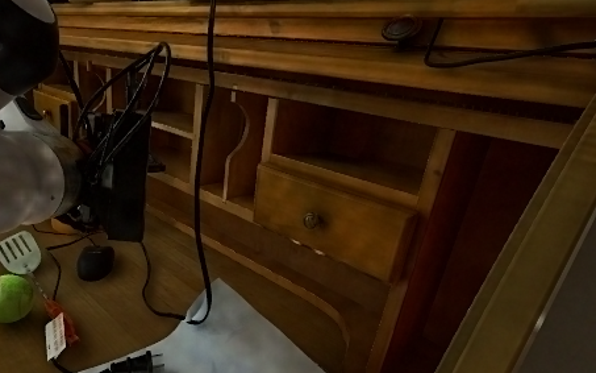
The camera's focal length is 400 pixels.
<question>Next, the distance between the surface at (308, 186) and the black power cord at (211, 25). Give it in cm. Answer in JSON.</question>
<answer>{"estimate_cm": 21.4}</answer>
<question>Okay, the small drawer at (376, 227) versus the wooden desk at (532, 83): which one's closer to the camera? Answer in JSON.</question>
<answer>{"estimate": "wooden desk"}</answer>
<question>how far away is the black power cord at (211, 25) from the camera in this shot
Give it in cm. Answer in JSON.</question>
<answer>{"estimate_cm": 47.0}</answer>
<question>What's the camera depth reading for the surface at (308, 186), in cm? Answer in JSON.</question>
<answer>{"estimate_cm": 48.5}</answer>
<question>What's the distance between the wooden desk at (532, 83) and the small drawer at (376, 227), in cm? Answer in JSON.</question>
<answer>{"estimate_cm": 18.6}</answer>
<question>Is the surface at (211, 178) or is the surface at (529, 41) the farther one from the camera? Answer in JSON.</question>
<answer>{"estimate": "surface at (211, 178)"}</answer>
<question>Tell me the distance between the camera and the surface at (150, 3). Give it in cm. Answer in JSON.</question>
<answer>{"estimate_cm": 59.4}</answer>
